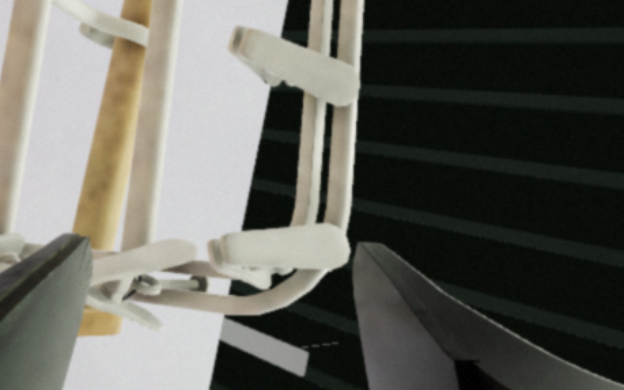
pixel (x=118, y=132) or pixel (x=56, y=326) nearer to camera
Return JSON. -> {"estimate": "pixel (x=56, y=326)"}
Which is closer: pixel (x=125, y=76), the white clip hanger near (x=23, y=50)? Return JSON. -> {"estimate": "white clip hanger near (x=23, y=50)"}
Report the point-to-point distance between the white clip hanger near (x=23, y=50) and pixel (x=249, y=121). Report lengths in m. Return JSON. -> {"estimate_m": 0.531}
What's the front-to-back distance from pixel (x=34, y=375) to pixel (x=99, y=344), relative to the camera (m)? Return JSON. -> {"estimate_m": 0.559}
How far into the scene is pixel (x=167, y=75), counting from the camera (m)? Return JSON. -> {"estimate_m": 0.271}
